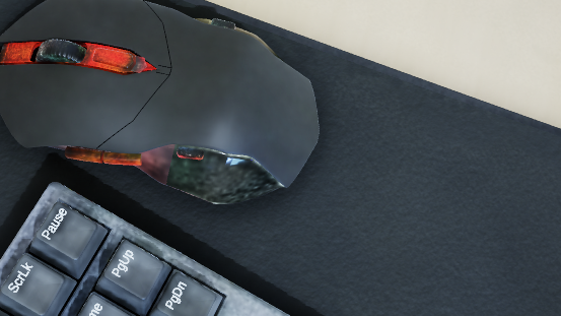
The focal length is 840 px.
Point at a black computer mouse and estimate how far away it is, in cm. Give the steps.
Location: (227, 122)
Endpoints: (2, 47), (317, 141)
Span in pixels = sqrt((317 - 2)^2 + (141 - 47)^2) = 329 px
Actual span ≈ 11.9 cm
Depth = focal length * actual span / span in pixels = 840 * 11.9 / 329 = 30.4 cm
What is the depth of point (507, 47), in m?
0.354
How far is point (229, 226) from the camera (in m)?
0.306
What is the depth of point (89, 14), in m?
0.302
